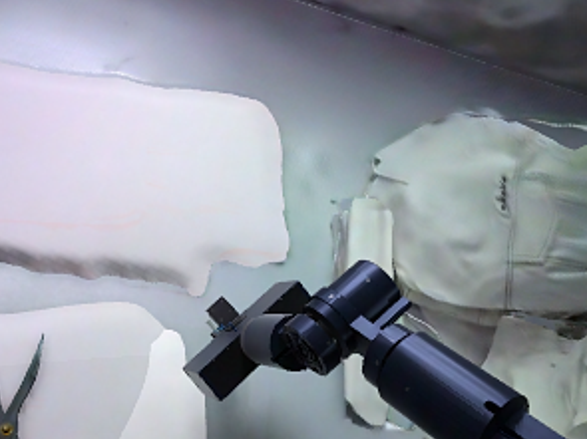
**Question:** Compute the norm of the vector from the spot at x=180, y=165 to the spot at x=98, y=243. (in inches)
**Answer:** 7.8 in

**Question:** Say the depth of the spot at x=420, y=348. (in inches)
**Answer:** 25.4 in

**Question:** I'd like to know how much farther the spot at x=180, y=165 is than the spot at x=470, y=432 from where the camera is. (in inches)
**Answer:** 23.4 in

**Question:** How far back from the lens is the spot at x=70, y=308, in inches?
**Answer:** 39.8 in

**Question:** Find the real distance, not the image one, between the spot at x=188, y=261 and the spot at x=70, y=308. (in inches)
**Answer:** 7.1 in

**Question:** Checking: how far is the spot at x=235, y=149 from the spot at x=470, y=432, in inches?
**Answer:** 29.5 in

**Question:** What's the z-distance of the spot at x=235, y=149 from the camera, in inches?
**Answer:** 48.8 in

